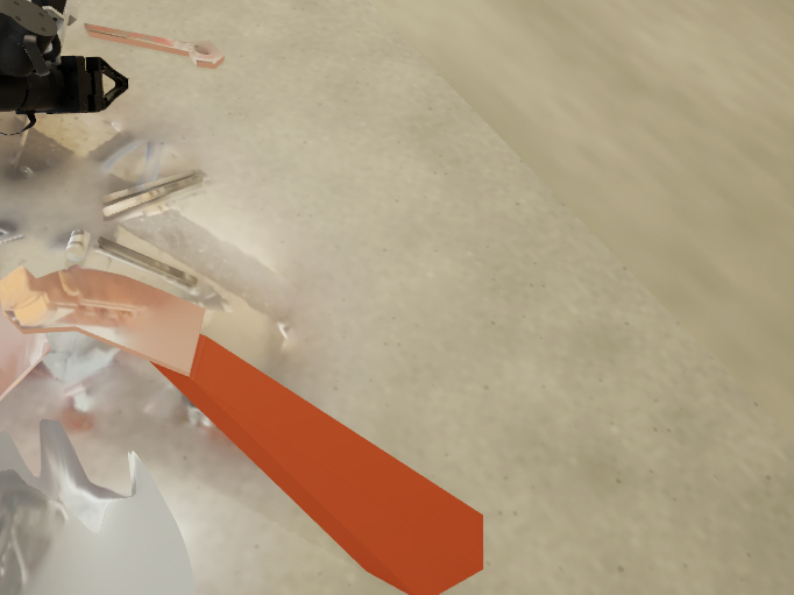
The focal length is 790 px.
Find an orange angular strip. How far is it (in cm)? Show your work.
Pixel: (412, 557)
Edge pixels: (46, 274), (477, 572)
Apparent span = √((477 - 46)² + (572 - 274)²) = 524 px
Actual span ≈ 60.1 cm
Distance = focal length · actual span / apparent span = 790 · 60.1 / 524 = 90.6 cm
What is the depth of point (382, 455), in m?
0.919
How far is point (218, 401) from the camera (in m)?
0.888
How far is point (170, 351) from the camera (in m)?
0.905
